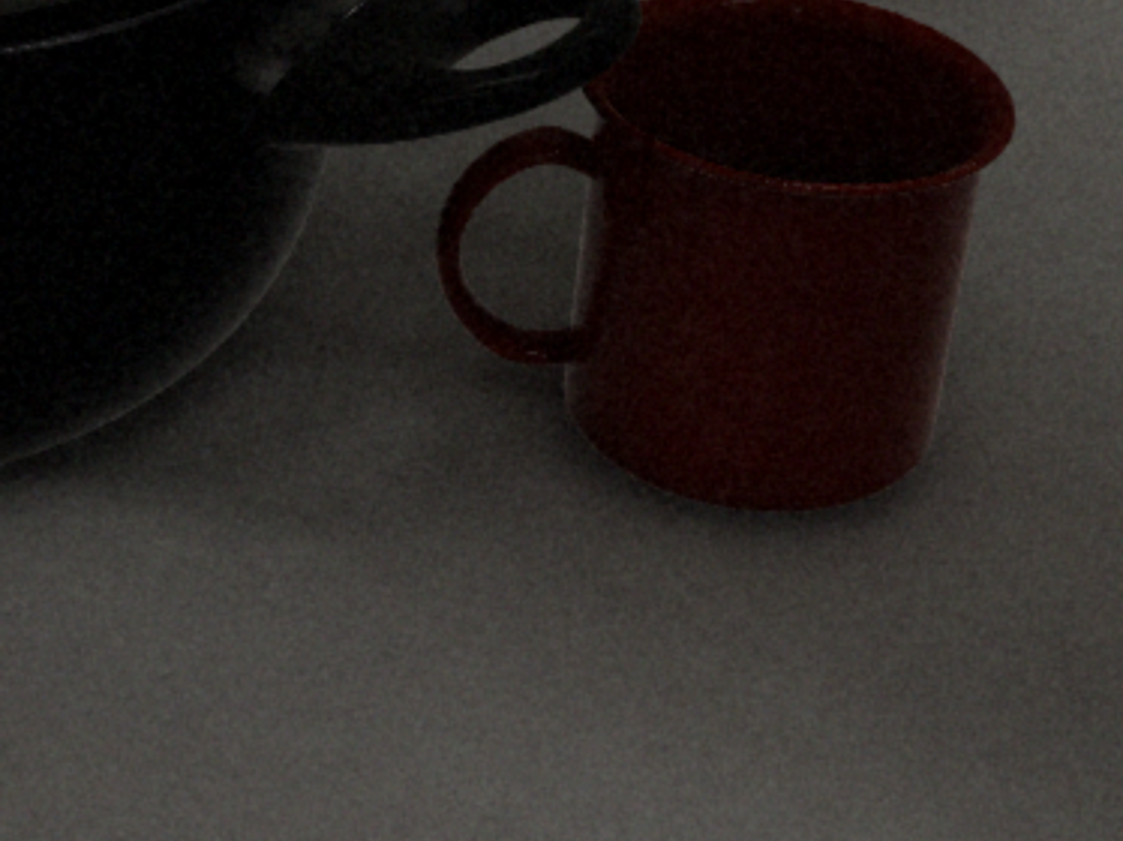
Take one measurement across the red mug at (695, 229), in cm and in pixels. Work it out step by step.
True span ≈ 10.3 cm
Opposite edges: (466, 168), (957, 299)
Span in the image = √((957 − 466)² + (299 − 168)²) = 508 px
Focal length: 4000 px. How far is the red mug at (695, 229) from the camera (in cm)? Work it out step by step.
Distance = focal length × true span ÷ span in the image = 4000 × 10.3 ÷ 508 = 81.1 cm
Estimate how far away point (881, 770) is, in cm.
75.3
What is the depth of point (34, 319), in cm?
75.7
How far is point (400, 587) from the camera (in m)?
0.78
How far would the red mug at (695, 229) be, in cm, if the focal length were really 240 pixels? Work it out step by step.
Distance = focal length × true span ÷ span in the image = 240 × 10.3 ÷ 508 = 4.9 cm
